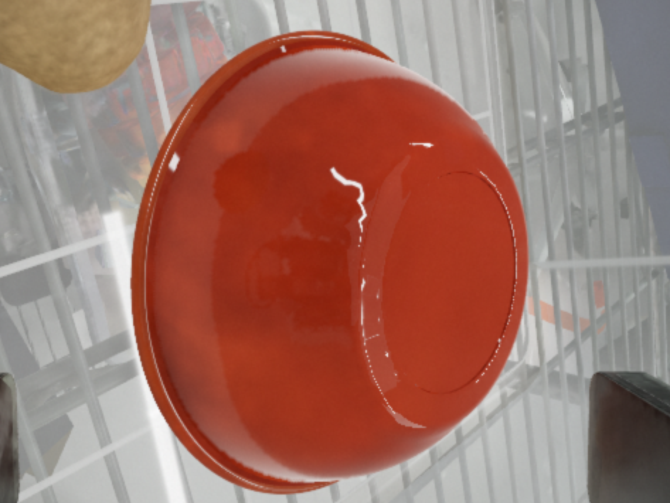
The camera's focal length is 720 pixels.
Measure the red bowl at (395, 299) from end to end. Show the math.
Actual span ≈ 13.6 cm
Edge pixels: (262, 41), (384, 470)
Span in pixels = √((384 − 262)² + (470 − 41)²) = 446 px
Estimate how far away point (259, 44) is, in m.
0.219
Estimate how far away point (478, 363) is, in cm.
22.7
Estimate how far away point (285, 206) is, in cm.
18.6
